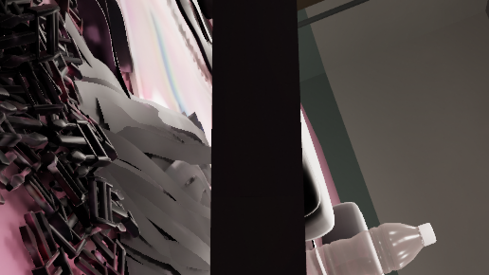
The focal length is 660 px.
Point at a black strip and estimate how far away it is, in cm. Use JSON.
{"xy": [244, 221], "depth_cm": 11.8}
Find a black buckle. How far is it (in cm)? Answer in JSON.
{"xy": [103, 210], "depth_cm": 30.3}
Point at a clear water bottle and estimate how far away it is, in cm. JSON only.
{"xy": [322, 266], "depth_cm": 94.2}
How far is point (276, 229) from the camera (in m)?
0.118
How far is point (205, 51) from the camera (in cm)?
70.0
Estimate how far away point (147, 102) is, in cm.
46.4
